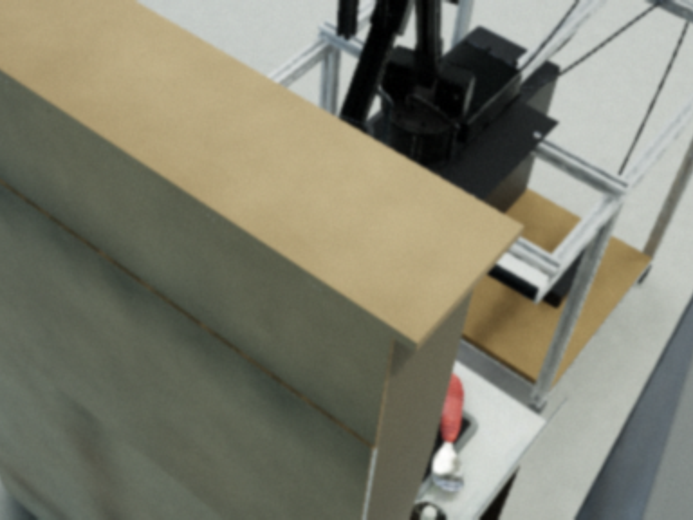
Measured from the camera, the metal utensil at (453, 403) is 1019 millimeters away.
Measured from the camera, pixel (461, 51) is 1237 millimeters away.
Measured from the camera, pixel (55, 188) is 740 millimeters away.
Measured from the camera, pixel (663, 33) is 2312 millimeters away.
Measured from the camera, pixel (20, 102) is 689 millimeters away.
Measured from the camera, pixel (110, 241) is 733 millimeters away.
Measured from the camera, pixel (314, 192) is 625 millimeters away.
